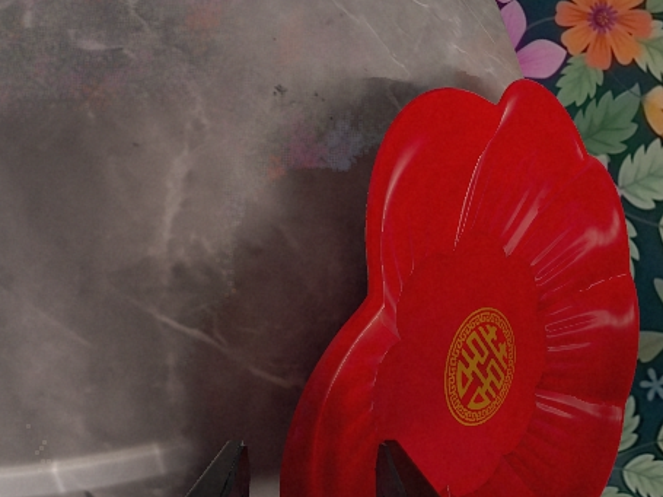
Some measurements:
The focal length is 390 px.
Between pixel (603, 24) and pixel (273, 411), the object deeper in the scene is pixel (603, 24).
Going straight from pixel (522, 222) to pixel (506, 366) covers 7.7 centimeters.
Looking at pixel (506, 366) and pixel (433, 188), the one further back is pixel (506, 366).
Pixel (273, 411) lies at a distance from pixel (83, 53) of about 13.7 centimeters.
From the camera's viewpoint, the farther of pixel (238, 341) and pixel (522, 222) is pixel (522, 222).
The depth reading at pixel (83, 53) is 9.7 centimeters.
